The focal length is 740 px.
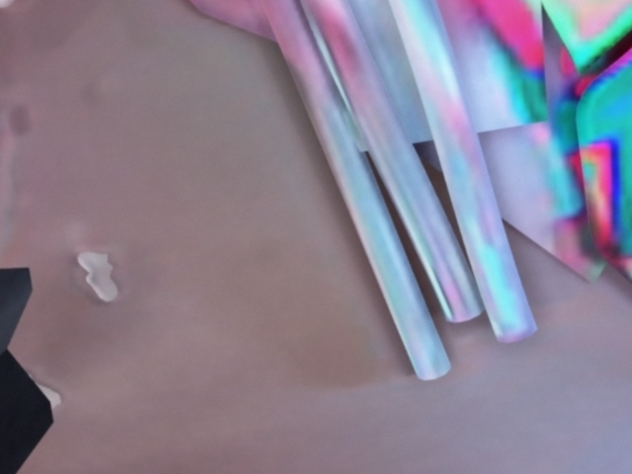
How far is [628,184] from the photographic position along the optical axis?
19.0 cm

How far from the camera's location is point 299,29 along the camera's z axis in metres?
0.18

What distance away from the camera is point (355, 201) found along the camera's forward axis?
0.20m

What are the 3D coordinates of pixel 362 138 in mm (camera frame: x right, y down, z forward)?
(12, -25, 191)

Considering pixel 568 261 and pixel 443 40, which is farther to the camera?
pixel 568 261

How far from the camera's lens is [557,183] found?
0.650 ft

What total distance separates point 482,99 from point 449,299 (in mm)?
54

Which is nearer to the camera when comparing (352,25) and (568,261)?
(352,25)

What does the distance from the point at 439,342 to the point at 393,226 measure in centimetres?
3.6

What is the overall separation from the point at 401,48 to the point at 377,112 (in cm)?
1.8

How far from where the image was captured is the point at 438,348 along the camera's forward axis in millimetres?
207

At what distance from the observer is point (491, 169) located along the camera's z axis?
198mm

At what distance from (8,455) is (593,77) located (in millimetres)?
166

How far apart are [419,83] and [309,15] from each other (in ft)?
0.10

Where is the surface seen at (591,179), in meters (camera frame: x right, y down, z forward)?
(0.072, -0.015, 0.192)

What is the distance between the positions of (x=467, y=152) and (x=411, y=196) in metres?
0.02

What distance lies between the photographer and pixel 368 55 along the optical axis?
184 millimetres

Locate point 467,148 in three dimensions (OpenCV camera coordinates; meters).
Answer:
(0.038, -0.022, 0.184)

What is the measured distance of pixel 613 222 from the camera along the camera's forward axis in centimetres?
19.4

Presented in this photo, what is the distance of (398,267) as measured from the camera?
0.656 feet
